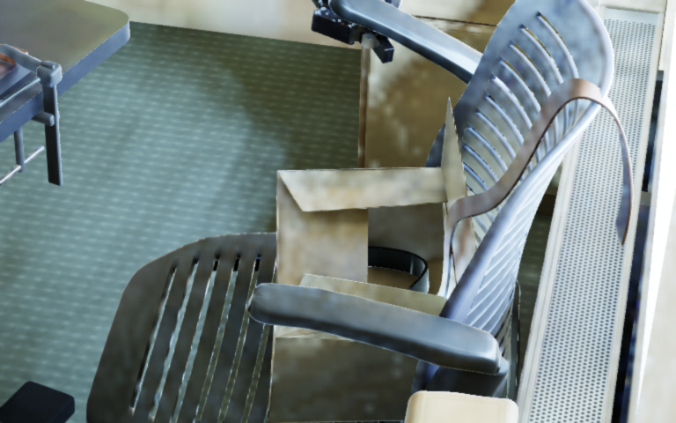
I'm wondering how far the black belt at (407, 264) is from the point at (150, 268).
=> 0.33 metres
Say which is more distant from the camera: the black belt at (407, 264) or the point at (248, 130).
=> the point at (248, 130)
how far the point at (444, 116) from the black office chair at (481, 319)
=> 1.25 metres
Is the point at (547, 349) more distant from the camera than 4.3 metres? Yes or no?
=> no
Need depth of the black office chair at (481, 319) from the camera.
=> 1.99 metres
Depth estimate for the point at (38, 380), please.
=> 2.90 metres
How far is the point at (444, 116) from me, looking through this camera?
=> 3.21 metres
